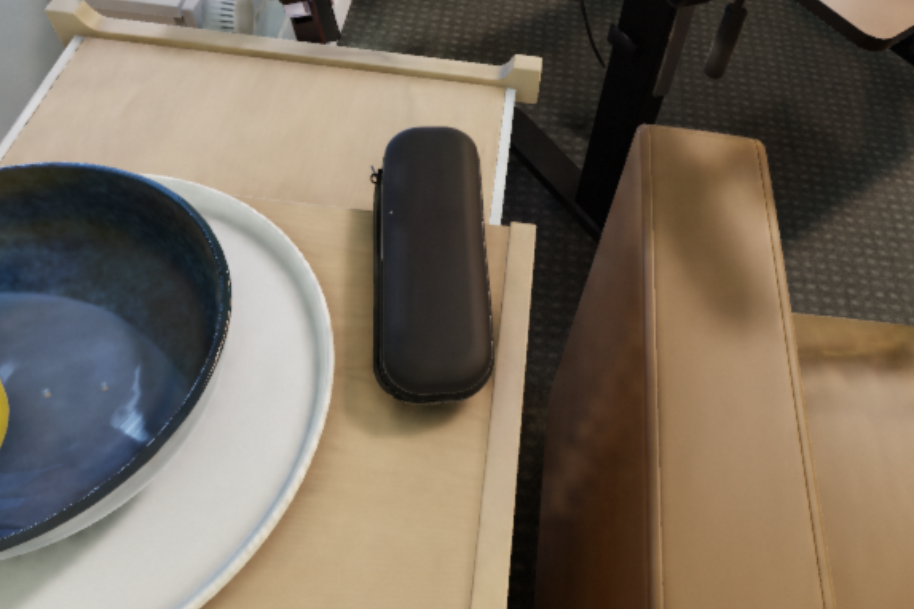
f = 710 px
**Is the breadth of the black eyeglass case near [429, 364] smaller than 5 cm?**
No.

**The black eyeglass case near [429, 364] — depth? (in cm)**
About 35.9 cm.

